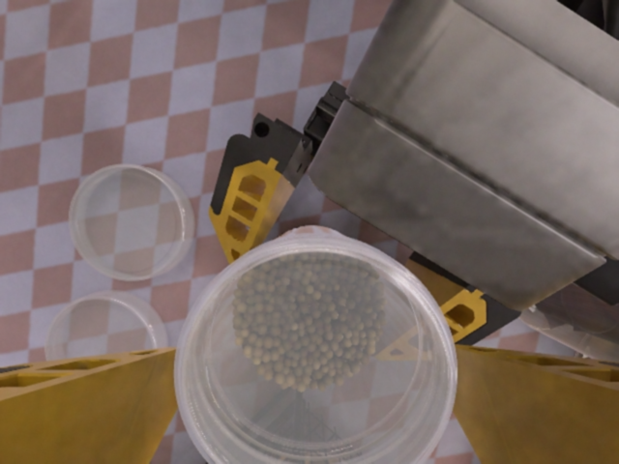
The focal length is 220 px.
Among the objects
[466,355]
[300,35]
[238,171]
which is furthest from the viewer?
[300,35]

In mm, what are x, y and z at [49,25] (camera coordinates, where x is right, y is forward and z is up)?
(-189, 163, 150)

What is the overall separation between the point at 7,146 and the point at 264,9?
21.8cm

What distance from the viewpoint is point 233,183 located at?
0.319 ft

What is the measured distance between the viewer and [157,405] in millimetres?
62

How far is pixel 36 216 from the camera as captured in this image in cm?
17.3

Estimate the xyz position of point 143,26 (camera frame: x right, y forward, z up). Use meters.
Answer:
(-0.121, 0.163, 0.149)

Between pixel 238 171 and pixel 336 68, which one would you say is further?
pixel 336 68

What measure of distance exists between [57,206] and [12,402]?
210 mm

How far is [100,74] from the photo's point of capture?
6.52 inches

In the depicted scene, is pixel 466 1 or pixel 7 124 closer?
pixel 466 1

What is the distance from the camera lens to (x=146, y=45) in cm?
16.4

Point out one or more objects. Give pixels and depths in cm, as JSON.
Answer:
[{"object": "clear plastic lid", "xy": [316, 324], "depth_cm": 6.5}]

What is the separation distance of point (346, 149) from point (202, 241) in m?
0.171

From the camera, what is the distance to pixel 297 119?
0.550 ft

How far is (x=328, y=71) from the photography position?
0.165 m

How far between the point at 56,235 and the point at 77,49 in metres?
0.139

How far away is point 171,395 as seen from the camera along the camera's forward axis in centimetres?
6.8
